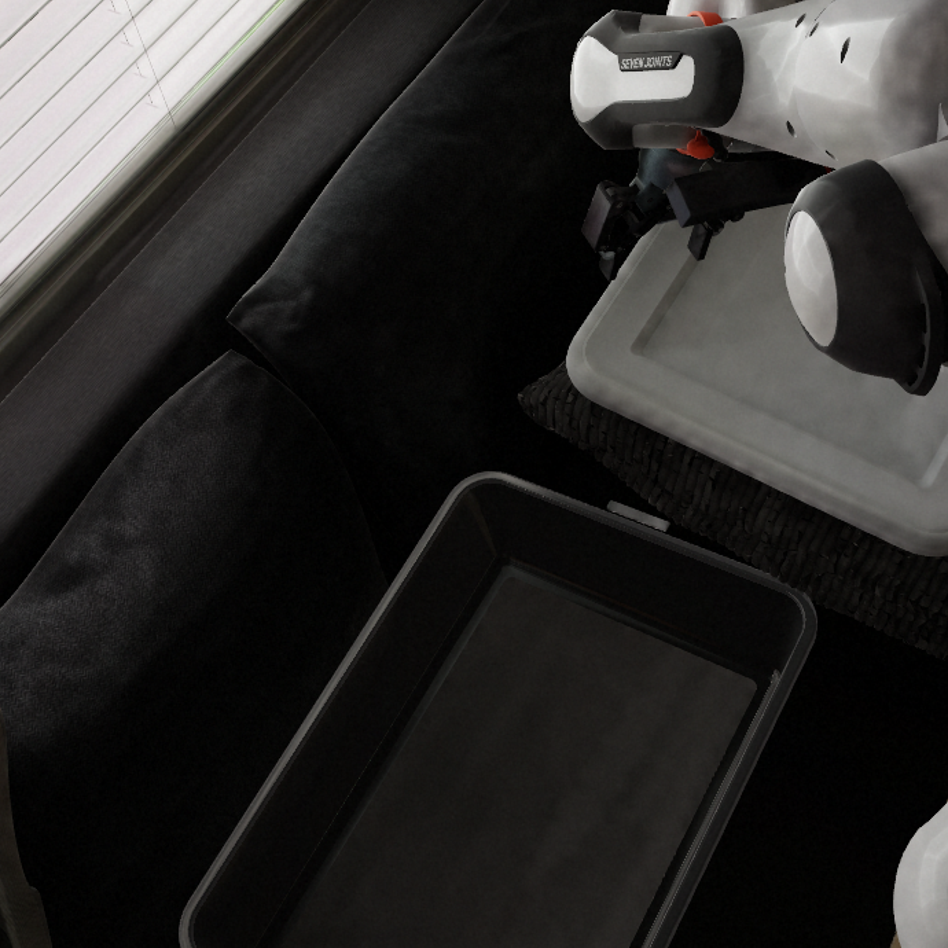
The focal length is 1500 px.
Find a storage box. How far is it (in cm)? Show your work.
Location: (584, 815)
Endpoints: (324, 688), (704, 870)
Size in the image = sqrt((704 - 324)**2 + (870 - 688)**2) = 421 px
Actual size ~ 40.6 cm
Distance = focal length * actual size / size in the image = 1500 * 40.6 / 421 = 144.7 cm
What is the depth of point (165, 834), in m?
1.36
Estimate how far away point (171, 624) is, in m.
1.36
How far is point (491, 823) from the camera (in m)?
1.50
